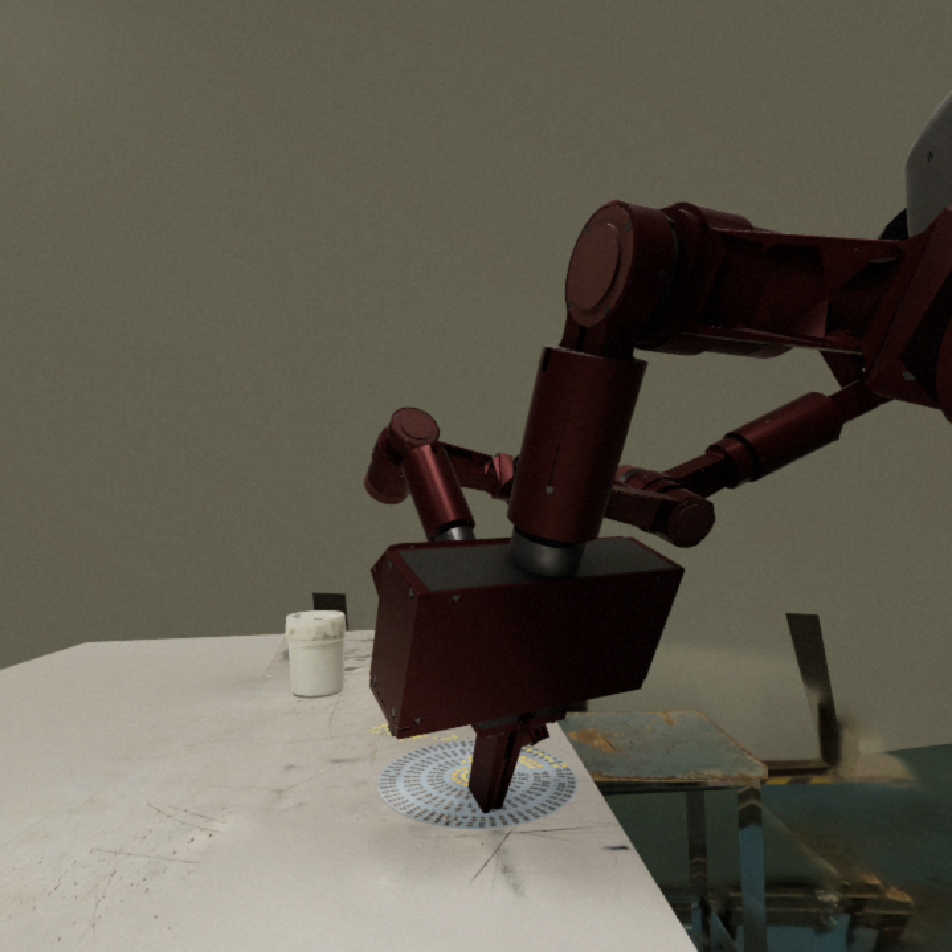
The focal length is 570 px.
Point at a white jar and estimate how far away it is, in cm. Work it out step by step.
Position in the image: (325, 657)
Endpoints: (315, 638), (318, 697)
Span in pixels = √((318 - 315)² + (697 - 638)²) = 59 px
Physical span ≈ 6.6 cm
Distance = focal length · physical span / span in pixels = 570 · 6.6 / 59 = 63.8 cm
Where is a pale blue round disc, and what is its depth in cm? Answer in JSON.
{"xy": [535, 787], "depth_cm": 38.8}
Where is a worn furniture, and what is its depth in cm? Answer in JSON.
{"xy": [615, 754], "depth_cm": 98.8}
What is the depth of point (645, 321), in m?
0.245
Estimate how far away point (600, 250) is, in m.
0.237
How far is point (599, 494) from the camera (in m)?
0.264
